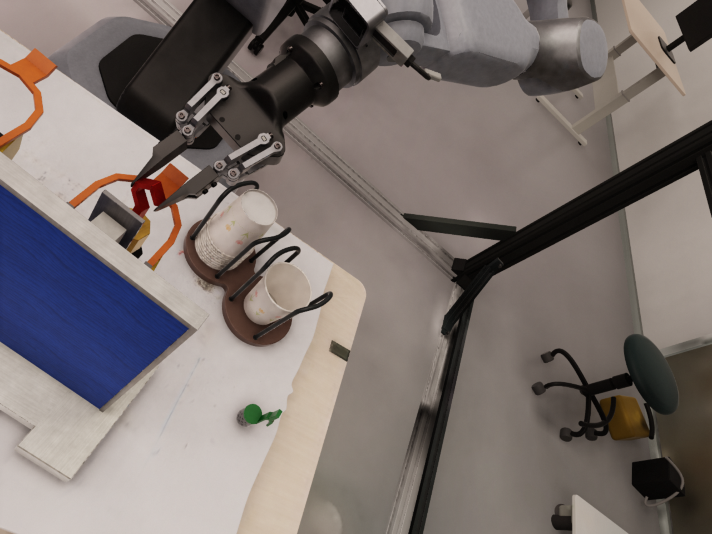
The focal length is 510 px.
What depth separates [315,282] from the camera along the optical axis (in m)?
0.83

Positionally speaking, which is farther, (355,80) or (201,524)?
(201,524)

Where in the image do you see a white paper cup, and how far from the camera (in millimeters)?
(287, 297), 733 millimeters

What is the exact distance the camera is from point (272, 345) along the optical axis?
0.73 metres

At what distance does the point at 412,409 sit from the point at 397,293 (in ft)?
1.39

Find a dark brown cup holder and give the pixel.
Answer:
(233, 314)

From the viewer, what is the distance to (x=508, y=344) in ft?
7.20

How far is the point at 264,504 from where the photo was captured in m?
0.65

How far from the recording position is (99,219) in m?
0.39

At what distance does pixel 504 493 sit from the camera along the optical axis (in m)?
1.80

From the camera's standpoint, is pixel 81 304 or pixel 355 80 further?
pixel 355 80

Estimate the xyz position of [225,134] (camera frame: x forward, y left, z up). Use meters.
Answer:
(0.453, 0.116, 0.117)

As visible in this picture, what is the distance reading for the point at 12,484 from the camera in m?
0.49

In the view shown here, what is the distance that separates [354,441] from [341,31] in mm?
1278

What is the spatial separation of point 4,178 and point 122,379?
215mm

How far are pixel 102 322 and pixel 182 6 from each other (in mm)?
1806

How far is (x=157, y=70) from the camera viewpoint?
1121mm

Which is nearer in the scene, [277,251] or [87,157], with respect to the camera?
[87,157]

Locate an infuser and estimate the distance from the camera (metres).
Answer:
(256, 417), 0.642 metres

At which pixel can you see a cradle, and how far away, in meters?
(124, 212), 0.386 meters

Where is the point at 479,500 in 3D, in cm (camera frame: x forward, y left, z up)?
(171.3, -41.3, -78.3)
